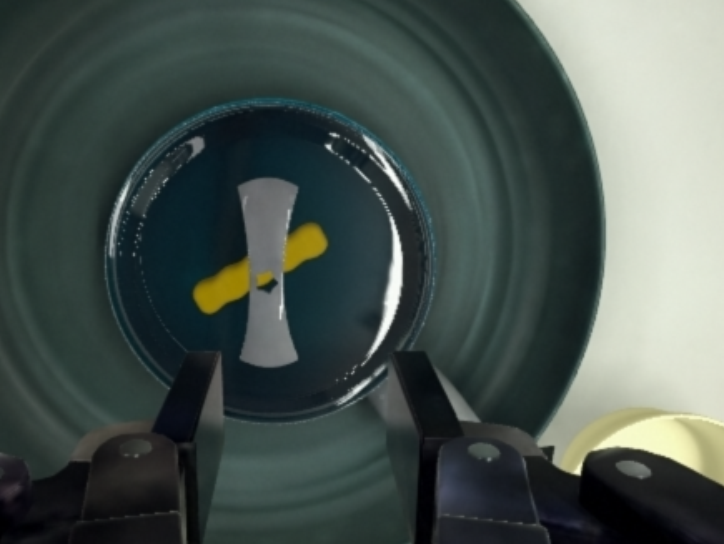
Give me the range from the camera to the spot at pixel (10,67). 22.8 centimetres
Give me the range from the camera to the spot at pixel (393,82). 25.1 centimetres
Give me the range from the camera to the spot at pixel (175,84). 24.2 centimetres
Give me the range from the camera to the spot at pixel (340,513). 28.4 centimetres
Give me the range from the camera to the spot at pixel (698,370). 30.4 centimetres
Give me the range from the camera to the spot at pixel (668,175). 28.0 centimetres
